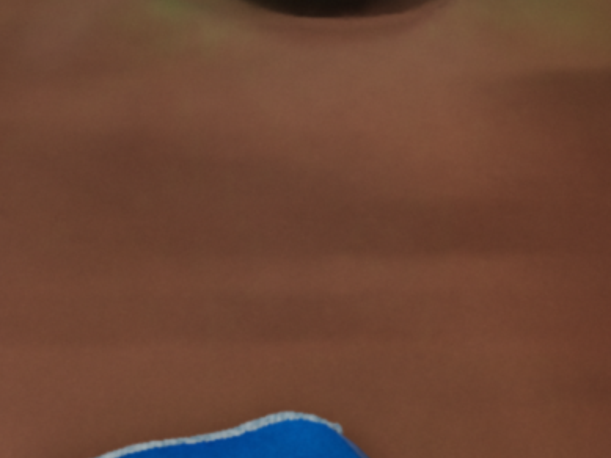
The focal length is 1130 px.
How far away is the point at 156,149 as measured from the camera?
0.54m

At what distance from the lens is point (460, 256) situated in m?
0.47

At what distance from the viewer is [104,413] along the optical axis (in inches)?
15.53

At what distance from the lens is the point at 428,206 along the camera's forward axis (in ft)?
1.65

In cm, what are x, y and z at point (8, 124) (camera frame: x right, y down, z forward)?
(-15.0, -5.3, 56.5)

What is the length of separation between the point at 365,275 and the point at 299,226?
44 mm

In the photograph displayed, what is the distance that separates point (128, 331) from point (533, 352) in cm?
15.3

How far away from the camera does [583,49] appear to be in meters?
0.63

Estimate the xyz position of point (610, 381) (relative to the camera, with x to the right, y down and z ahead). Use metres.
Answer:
(0.109, 0.055, 0.409)

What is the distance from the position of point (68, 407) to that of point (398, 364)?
0.12 metres

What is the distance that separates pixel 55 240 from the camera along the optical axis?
48.2 centimetres

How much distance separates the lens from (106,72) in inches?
24.06

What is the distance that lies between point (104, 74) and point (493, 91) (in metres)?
0.21

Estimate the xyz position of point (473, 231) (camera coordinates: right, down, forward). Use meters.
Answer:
(0.071, 0.001, 0.487)

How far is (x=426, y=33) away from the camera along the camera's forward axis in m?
0.65

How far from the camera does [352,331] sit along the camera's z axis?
432mm

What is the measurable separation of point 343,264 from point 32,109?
0.21 meters
